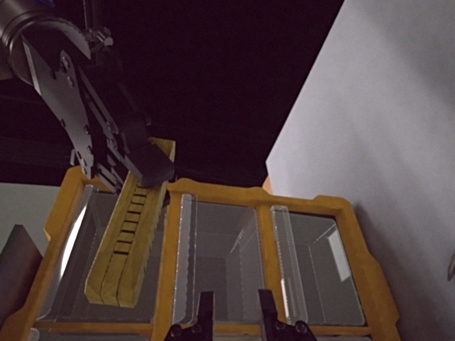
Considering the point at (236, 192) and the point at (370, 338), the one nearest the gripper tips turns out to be the point at (236, 192).
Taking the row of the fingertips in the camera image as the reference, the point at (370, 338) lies below it.
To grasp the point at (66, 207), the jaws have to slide left.
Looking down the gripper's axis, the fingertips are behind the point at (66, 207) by 88 mm.
